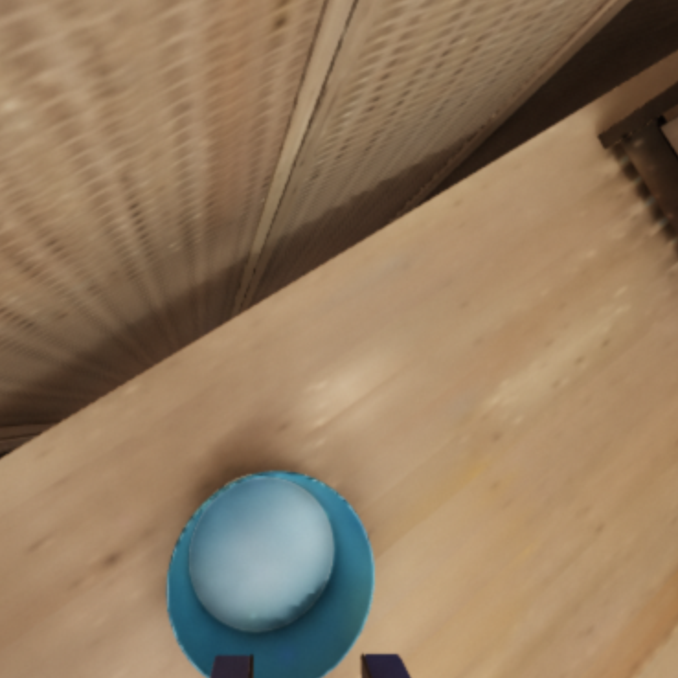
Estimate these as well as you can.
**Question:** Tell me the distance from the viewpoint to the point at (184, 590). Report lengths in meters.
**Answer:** roughly 0.194m

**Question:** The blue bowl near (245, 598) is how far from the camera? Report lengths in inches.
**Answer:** roughly 8.7in

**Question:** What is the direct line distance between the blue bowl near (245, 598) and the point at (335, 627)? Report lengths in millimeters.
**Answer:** roughly 58mm

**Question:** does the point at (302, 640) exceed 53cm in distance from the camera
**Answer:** no

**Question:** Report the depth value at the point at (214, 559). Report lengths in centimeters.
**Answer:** roughly 21.9cm

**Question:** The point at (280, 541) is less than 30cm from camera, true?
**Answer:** yes

